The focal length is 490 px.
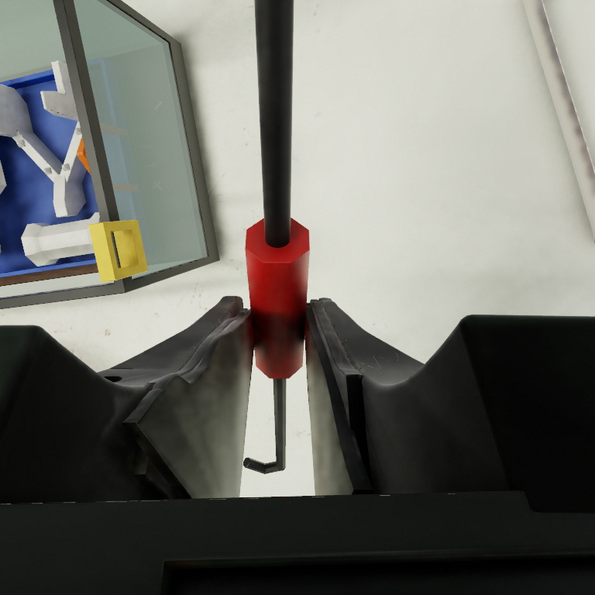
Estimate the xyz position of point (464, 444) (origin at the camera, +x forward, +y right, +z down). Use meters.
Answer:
(0.033, 0.011, 0.010)

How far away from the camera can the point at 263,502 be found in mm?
26

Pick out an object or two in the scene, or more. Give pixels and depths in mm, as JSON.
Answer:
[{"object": "red hook", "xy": [277, 325], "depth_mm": 132}, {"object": "bone", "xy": [53, 239], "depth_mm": 305}]

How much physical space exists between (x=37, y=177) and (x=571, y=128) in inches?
12.86

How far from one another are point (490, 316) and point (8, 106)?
0.349 m

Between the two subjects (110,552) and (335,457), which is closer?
(110,552)

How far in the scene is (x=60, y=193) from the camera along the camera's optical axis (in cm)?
30.3

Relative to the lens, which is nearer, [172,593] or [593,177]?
[172,593]

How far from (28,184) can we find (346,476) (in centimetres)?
33.8

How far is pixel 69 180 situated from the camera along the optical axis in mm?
306

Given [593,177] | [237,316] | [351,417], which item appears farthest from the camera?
[593,177]

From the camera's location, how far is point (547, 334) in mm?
32

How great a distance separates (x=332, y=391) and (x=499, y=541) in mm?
57

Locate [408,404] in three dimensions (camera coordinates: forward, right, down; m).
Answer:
(0.047, 0.011, 0.010)

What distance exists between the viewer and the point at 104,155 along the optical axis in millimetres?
221

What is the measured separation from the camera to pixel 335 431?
0.073m

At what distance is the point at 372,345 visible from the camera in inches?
3.78

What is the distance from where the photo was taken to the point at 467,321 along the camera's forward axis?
0.033 meters
